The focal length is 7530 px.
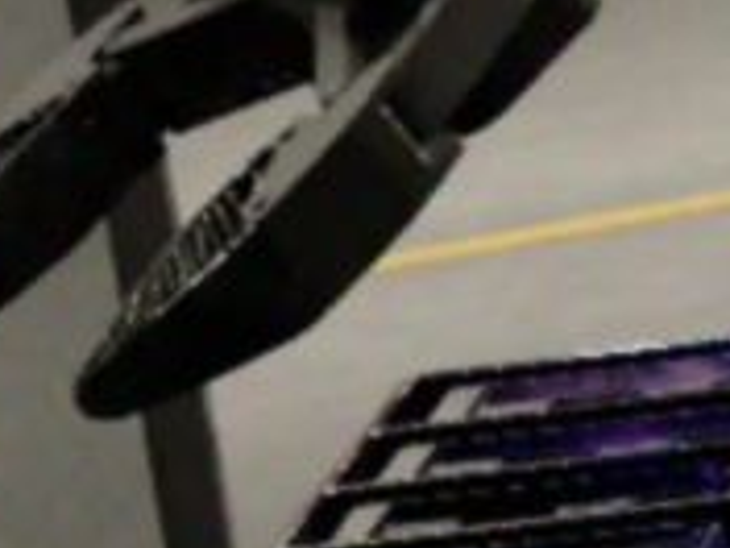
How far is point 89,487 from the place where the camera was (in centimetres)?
223.1

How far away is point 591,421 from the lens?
6.319ft

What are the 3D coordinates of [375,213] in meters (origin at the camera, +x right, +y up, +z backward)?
(0.002, 0.013, -1.609)

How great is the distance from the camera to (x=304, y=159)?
1.604 meters

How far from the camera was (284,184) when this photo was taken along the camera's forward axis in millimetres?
1601

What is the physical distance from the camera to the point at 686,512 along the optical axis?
71.19 inches

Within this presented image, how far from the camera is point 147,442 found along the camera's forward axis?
2.234 metres

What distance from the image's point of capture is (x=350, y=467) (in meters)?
1.910

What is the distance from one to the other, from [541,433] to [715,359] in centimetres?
7.0

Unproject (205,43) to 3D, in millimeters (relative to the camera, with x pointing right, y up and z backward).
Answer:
(-36, 52, -1706)

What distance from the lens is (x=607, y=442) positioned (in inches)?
75.54

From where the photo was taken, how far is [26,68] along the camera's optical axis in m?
2.208

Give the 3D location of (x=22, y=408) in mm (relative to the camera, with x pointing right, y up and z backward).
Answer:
(-101, -40, -2225)
